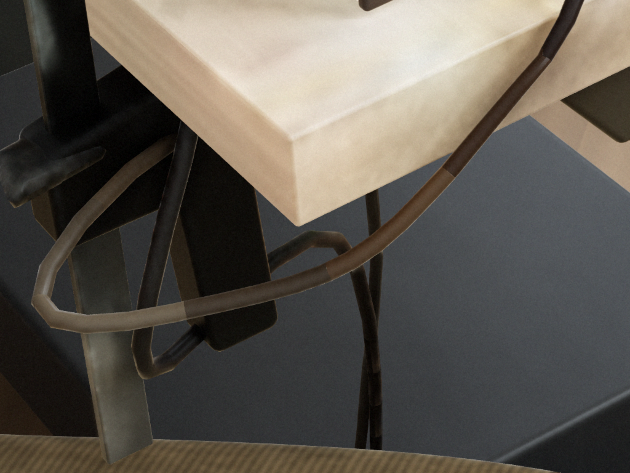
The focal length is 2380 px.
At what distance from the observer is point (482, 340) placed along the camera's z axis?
1.304 meters

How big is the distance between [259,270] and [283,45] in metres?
0.133

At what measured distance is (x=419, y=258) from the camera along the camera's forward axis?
1362 millimetres

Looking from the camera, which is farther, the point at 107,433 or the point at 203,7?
the point at 107,433

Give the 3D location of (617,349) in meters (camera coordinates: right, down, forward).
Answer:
(0.164, 0.061, 1.291)

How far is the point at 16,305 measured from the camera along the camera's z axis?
1359 millimetres

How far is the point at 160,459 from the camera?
883 mm

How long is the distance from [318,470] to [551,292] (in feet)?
1.578

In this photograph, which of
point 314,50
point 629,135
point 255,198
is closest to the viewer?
point 314,50

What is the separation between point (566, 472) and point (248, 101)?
69.1 cm

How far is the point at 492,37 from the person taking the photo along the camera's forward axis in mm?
627

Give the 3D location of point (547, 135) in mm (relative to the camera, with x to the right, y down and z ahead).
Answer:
(141, -61, 1443)

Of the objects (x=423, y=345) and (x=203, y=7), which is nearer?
(x=203, y=7)

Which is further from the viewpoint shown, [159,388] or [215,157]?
[159,388]

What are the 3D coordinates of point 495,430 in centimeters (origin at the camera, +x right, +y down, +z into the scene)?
(9.5, 10.2, 124.9)

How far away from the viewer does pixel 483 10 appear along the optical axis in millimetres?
637

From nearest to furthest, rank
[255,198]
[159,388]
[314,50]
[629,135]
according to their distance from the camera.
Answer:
1. [314,50]
2. [629,135]
3. [255,198]
4. [159,388]

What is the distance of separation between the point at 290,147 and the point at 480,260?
2.502 feet

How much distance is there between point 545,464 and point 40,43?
64.3 centimetres

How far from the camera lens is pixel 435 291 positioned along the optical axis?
1.339 m

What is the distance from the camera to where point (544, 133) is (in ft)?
4.739

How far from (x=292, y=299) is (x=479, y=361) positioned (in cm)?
11.9

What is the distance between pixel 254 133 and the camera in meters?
0.616
